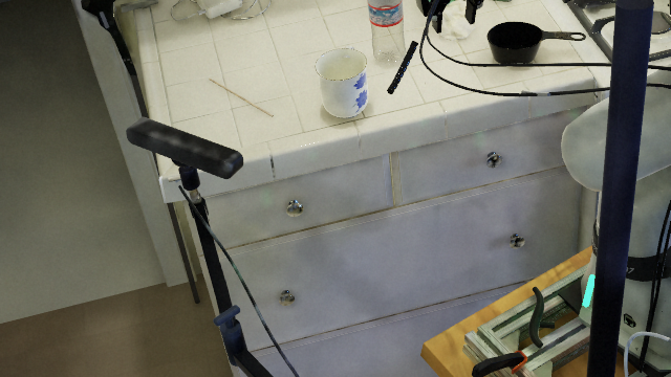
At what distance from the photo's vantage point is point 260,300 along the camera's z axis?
2.05 metres

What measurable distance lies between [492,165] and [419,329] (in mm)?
475

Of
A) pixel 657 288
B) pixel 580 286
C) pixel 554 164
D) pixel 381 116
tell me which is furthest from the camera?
pixel 554 164

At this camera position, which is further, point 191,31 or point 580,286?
point 191,31

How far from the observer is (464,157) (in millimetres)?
1919

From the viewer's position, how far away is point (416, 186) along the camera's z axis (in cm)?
194.1

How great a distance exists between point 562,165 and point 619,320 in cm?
97.1

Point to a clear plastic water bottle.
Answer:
(386, 13)

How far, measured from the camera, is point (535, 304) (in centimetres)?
158.4

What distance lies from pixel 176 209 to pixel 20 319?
1.814ft

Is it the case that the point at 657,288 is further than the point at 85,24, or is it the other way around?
the point at 85,24

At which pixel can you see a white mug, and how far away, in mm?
(346, 85), 1775 mm

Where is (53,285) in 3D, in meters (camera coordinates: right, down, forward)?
(-0.782, 0.269, 2.888)

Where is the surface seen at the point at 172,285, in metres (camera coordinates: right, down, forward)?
(-0.445, 0.264, 2.835)

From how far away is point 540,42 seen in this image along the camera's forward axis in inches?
73.52

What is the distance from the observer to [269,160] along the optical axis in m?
1.80

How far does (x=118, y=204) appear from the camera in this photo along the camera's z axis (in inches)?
121.83

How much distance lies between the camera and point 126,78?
2.35 m

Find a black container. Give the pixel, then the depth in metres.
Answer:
(506, 36), 1.931 metres

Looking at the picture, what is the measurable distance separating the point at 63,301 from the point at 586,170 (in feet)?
6.24
